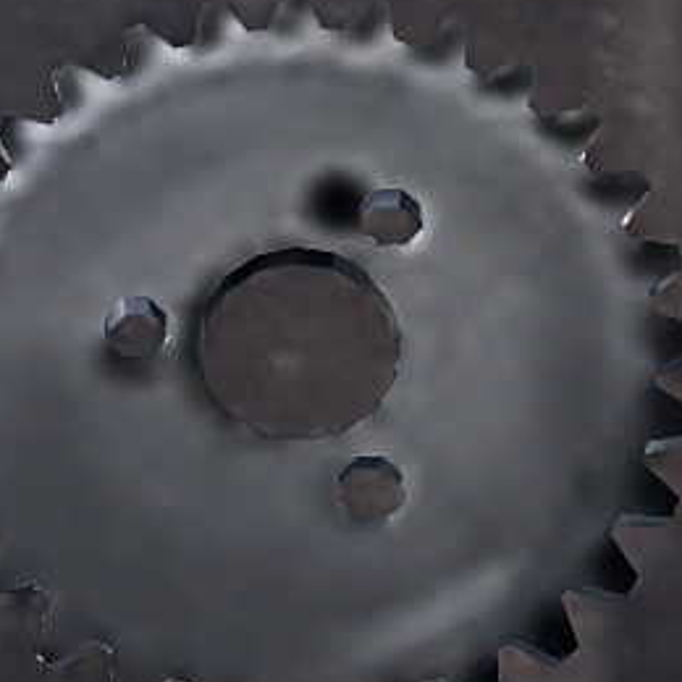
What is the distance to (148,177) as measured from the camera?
0.134 m

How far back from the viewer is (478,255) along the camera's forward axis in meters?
0.133

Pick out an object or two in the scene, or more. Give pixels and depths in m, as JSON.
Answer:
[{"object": "grey sprocket", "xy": [491, 326], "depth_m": 0.131}]

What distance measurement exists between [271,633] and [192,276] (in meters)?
0.029

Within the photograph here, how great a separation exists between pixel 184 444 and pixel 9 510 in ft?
0.047

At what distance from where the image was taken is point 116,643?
0.122 metres

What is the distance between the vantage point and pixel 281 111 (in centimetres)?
13.7

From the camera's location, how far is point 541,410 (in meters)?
0.129

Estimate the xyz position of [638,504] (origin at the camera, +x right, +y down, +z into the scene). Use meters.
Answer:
(0.022, 0.012, 0.127)

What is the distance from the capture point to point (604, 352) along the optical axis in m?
0.131

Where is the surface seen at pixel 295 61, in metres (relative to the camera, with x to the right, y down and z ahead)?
(-0.004, -0.023, 0.138)

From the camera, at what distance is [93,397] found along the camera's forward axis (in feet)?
0.420

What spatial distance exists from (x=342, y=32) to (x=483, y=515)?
0.043 meters

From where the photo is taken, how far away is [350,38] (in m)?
0.139
